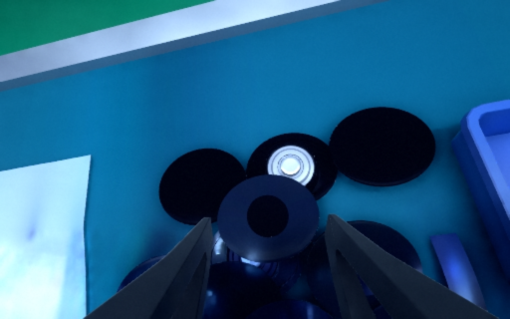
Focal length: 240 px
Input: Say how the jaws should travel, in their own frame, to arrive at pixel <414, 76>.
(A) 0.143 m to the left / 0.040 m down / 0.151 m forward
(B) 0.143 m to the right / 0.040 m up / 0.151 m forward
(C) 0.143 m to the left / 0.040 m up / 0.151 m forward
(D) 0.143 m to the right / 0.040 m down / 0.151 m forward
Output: B
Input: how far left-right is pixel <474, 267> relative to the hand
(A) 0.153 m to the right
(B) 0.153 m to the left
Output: A
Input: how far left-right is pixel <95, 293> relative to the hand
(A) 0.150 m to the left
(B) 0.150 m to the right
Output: A
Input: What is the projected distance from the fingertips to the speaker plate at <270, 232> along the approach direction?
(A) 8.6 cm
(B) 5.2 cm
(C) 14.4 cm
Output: B
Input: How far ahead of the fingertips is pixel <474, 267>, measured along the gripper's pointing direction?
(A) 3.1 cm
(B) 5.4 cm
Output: A
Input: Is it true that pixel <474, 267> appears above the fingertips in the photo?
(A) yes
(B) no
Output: B
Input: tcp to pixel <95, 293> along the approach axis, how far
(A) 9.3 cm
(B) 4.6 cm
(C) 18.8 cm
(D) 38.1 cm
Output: B
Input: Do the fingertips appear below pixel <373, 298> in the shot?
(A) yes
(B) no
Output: B
